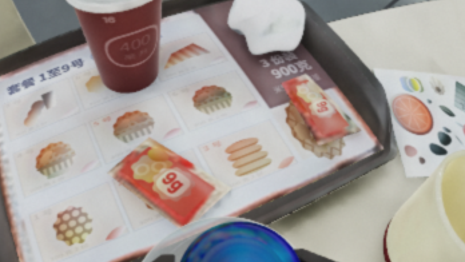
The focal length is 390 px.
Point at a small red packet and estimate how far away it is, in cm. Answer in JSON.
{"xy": [181, 181], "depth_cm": 33.6}
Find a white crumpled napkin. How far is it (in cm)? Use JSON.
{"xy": [266, 4], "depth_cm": 40.6}
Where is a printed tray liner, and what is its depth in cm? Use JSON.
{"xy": [194, 99], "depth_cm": 38.5}
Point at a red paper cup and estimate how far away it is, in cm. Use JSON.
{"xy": [138, 43], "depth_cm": 32.7}
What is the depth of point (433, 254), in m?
0.244
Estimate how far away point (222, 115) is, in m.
0.377
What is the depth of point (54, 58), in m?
0.419
